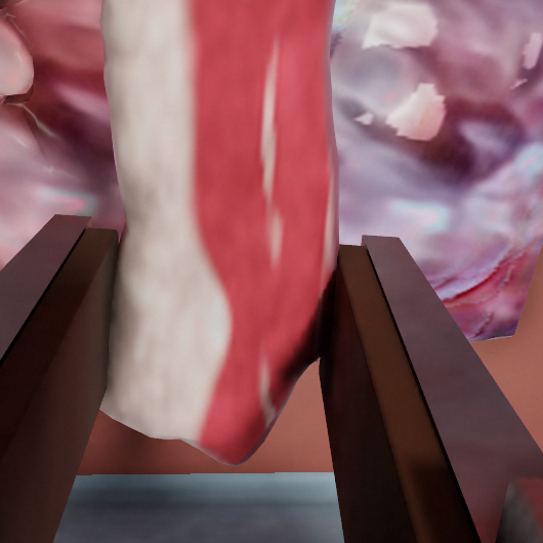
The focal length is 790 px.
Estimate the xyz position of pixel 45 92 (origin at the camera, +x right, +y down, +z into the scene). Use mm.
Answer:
(-47, -38, 164)

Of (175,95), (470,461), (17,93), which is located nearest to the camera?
(470,461)

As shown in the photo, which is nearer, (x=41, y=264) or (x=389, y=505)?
(x=389, y=505)

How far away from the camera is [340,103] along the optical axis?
6.40 inches

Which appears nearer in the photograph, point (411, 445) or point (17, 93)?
point (411, 445)

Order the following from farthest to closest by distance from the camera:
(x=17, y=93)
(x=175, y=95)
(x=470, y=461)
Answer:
(x=17, y=93) > (x=175, y=95) > (x=470, y=461)

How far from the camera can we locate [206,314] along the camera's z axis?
0.242 feet

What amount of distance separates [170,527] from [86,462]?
29mm

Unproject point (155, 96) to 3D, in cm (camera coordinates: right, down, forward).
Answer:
(-1.0, -1.5, 6.6)

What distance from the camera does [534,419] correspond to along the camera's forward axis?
7.78 inches

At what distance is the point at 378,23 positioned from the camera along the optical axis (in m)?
0.156

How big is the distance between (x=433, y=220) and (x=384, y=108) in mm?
27

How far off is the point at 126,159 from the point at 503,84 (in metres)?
0.113

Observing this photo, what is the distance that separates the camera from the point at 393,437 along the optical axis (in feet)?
0.156

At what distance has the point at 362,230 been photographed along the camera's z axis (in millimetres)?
173

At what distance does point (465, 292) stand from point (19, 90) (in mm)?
106

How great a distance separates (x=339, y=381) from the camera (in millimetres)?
69

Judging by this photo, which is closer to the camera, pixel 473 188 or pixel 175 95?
pixel 175 95

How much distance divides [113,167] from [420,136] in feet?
0.212

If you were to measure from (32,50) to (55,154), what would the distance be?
0.022m

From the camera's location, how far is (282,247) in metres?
0.071

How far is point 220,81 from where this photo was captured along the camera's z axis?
0.066 meters

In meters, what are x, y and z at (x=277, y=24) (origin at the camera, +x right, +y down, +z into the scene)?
(0.000, -0.020, 0.064)
